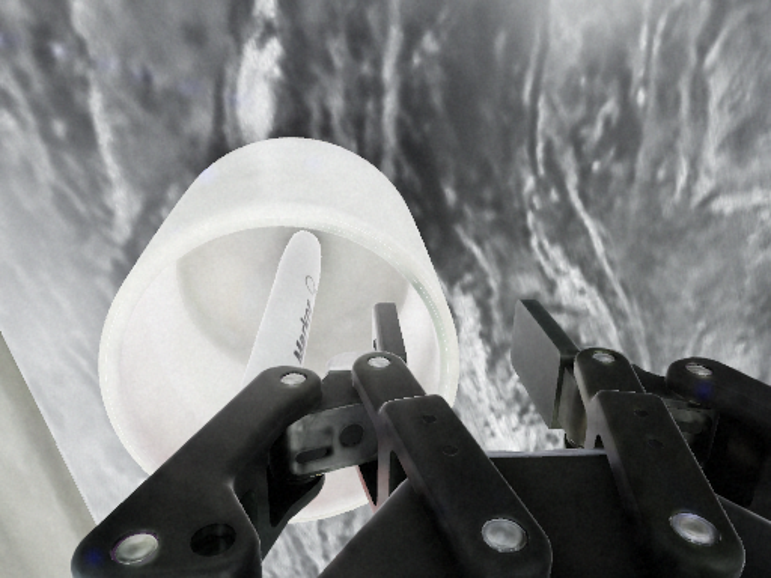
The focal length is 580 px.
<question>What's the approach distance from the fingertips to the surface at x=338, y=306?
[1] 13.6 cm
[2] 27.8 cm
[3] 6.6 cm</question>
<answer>3</answer>
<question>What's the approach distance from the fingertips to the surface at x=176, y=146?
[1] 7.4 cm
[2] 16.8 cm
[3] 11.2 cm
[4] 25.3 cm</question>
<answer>1</answer>
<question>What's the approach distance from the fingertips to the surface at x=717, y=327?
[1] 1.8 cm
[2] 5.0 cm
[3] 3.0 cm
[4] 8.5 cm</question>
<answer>4</answer>
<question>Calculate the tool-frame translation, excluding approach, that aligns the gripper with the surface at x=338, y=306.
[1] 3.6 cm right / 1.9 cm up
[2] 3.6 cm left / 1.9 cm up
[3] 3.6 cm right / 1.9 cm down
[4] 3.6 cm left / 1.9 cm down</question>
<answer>4</answer>
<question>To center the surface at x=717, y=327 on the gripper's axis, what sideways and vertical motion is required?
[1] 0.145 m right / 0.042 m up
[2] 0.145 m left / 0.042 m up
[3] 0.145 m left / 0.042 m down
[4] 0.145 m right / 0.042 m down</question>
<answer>4</answer>
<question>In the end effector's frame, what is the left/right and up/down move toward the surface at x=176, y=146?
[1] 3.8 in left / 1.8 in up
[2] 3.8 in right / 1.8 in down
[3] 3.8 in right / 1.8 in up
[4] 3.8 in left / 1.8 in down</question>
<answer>1</answer>
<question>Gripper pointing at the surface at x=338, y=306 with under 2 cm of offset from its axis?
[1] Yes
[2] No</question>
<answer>2</answer>
